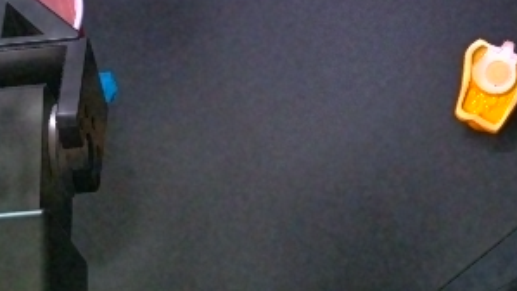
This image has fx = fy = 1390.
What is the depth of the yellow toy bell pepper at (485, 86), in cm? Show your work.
Actual span ≈ 5.9 cm
Edges: (460, 120), (515, 48)
Apparent span = sqrt((515 - 460)^2 + (120 - 48)^2) = 91 px
Depth = focal length * actual span / apparent span = 1390 * 5.9 / 91 = 90.1 cm
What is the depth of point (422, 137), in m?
0.899
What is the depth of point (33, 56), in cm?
38.9
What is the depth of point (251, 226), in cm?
87.1
